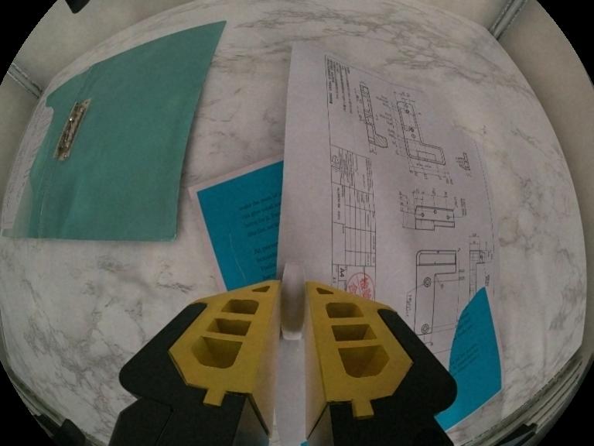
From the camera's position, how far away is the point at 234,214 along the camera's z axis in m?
0.159

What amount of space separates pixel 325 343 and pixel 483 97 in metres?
0.338

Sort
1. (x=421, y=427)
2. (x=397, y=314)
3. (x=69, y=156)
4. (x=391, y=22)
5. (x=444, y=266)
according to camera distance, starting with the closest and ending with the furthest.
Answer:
(x=421, y=427), (x=397, y=314), (x=444, y=266), (x=69, y=156), (x=391, y=22)

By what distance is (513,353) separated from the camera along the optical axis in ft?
0.425

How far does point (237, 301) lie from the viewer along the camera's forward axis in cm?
6.8

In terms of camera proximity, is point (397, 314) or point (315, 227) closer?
point (397, 314)

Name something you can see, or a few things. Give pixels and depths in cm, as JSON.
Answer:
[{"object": "green folder", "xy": [106, 185], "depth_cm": 16.3}]

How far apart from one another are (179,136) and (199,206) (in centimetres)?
7.1

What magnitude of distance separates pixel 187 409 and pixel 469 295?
0.671 ft

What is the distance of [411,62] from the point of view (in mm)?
197

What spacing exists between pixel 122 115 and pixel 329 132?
232 mm

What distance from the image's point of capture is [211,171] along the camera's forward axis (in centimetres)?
16.8

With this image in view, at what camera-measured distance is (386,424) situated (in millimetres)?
24

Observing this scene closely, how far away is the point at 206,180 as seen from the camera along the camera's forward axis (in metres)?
0.166

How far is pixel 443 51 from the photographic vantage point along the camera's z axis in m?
0.207

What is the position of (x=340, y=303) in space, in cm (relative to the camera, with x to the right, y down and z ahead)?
(1.4, 2.5, 6.7)

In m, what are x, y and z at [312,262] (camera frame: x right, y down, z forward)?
(0.007, 0.019, 0.106)

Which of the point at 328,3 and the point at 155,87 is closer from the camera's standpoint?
the point at 155,87
